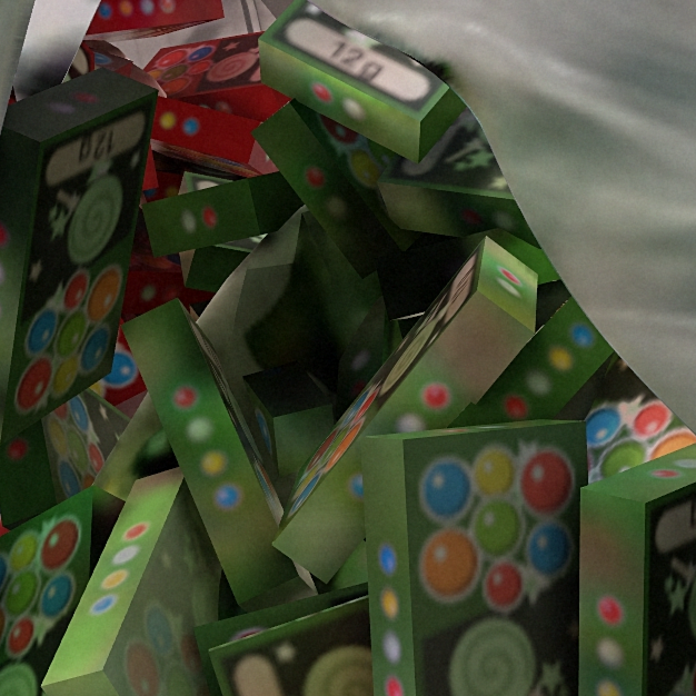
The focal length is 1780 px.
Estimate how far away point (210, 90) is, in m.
0.685
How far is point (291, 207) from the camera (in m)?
0.479
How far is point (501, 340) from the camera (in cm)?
37.8
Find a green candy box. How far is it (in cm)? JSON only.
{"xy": [28, 248], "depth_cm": 38.1}
